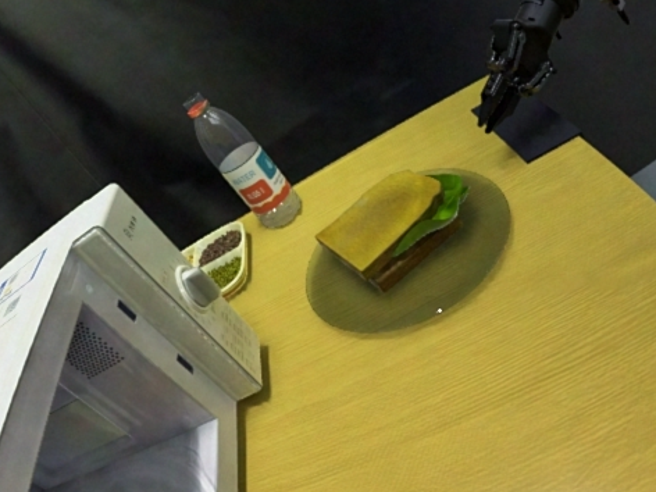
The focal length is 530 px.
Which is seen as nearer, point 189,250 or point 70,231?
point 70,231

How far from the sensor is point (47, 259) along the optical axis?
0.38 meters

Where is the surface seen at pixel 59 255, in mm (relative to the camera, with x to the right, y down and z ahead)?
(-210, 4, 375)

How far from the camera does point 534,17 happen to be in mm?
526

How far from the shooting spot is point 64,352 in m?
0.32

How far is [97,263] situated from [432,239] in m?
0.33

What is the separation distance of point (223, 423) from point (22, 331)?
0.22m

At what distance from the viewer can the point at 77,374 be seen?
40.2 cm

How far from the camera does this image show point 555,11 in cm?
52.6

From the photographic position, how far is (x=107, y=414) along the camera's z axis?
0.44m

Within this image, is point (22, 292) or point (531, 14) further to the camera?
point (531, 14)

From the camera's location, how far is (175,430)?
1.508 ft

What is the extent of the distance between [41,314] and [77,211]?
155mm

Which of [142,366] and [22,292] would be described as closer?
[22,292]

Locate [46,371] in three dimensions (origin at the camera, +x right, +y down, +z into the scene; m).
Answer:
(-0.176, 0.077, 0.290)

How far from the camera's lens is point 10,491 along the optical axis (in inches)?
8.45

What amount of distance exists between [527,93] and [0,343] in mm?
571
